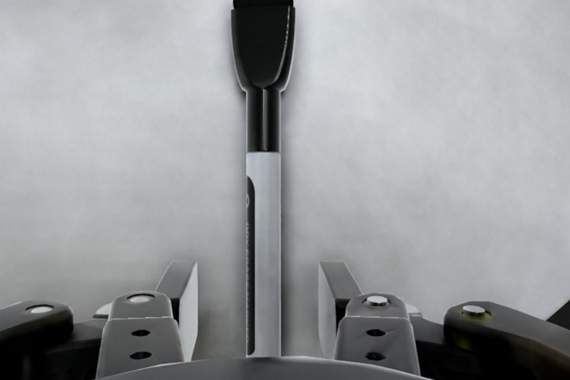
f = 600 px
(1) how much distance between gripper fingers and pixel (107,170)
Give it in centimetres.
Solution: About 5.9 cm
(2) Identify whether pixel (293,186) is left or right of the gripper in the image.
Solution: Right
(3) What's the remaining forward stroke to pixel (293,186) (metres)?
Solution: About 0.016 m
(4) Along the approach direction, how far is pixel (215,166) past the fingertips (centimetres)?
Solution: About 1.7 cm
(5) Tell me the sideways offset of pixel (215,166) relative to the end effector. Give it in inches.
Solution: Left by 0.5 in
